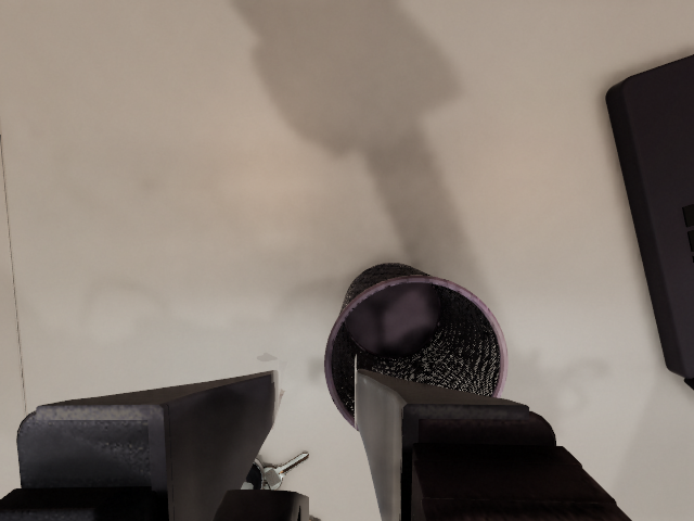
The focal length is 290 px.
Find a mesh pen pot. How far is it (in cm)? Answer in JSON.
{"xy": [369, 328], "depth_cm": 24.3}
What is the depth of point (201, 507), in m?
0.070
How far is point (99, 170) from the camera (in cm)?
23.7
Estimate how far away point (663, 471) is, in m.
0.252
